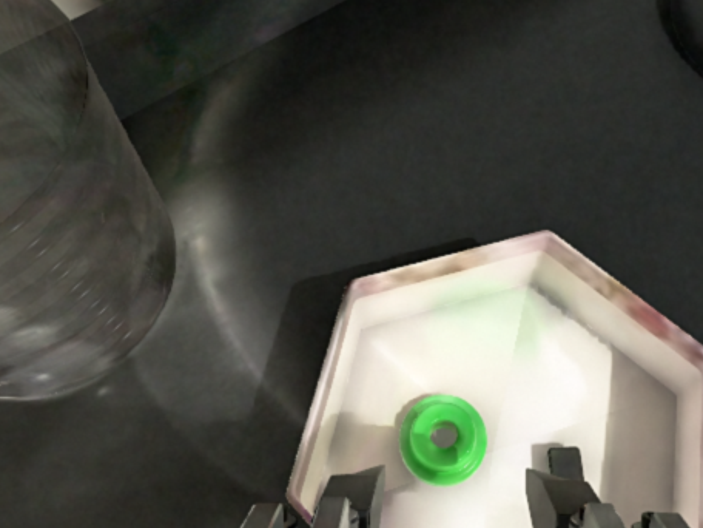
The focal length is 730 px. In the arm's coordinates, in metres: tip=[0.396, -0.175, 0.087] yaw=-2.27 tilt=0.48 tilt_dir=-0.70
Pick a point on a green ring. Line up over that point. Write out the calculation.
Green ring: pixel (438, 468)
Spot straight below the gripper: (450, 497)
Error right in the image ≈ -0.005 m
Error up in the image ≈ 0.008 m
Image right, in the arm's axes = (cos(yaw), sin(yaw)) = (cos(-2.27), sin(-2.27)) = (-0.644, -0.765)
Image up, in the arm's axes = (-sin(yaw), cos(yaw)) = (0.765, -0.644)
Move = error right × image right + error up × image up = -0.005 × (-0.644, -0.765) + 0.008 × (0.765, -0.644) = (0.009, -0.001) m
New position = tip + move = (0.396, -0.175) + (0.009, -0.001) = (0.405, -0.176) m
Length of the move = √(0.009² + (-0.001)²) = 0.009 m
Already lined up (within 0.02 m)? 0.009 < 0.02, so yes
